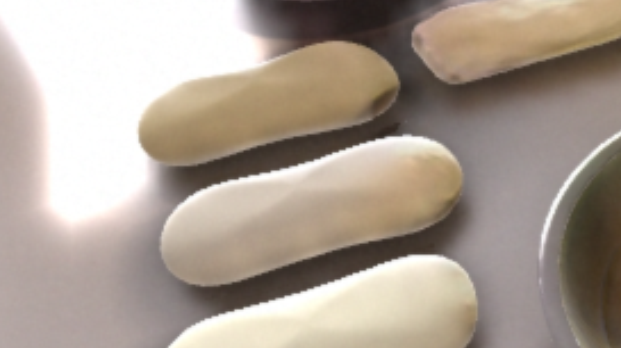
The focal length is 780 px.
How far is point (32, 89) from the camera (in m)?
0.482
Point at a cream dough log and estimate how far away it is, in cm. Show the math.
Location: (271, 214)
Edge pixels: (161, 251), (461, 167)
Size in pixels = √((461 - 161)² + (251 - 167)²) = 312 px
Physical size ≈ 14.0 cm
Depth = focal length × physical size / size in pixels = 780 × 14.0 / 312 = 35.0 cm
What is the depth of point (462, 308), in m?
0.306
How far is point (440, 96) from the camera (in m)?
0.411
